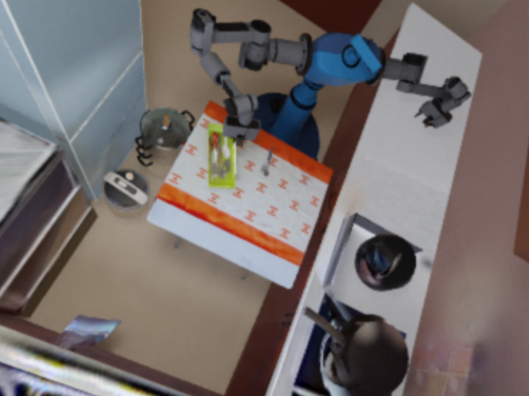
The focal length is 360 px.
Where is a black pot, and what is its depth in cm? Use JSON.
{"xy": [385, 253], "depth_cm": 151.5}
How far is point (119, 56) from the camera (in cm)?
148.7
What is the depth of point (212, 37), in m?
1.31
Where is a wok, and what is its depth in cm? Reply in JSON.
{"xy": [359, 342], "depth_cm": 133.1}
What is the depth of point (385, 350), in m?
1.36
